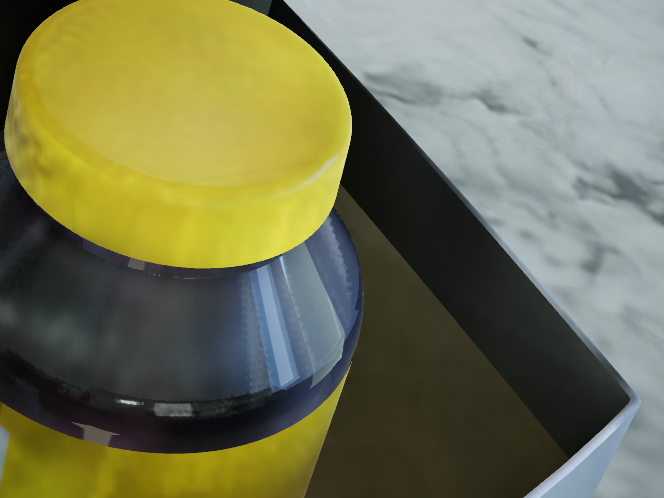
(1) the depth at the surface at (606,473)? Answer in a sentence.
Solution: From the viewpoint of this photo, the surface at (606,473) is 491 millimeters away.
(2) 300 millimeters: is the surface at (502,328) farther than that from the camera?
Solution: Yes.
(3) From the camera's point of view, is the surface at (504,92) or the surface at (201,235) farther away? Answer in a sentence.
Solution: Comparing the surface at (504,92) and the surface at (201,235), the more distant object is the surface at (504,92).
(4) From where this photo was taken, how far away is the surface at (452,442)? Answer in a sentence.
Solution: From where the picture was taken, the surface at (452,442) is about 387 millimeters away.
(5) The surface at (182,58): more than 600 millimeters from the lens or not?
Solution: No.
